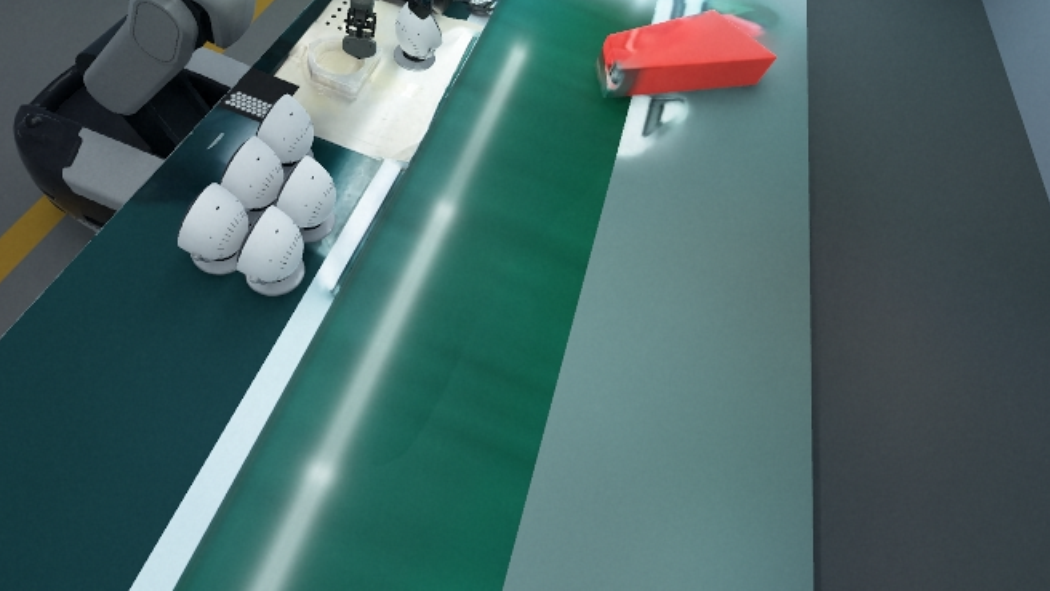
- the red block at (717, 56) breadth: 0.19 metres
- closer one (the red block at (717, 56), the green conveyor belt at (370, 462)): the green conveyor belt
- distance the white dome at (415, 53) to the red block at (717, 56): 0.75 metres
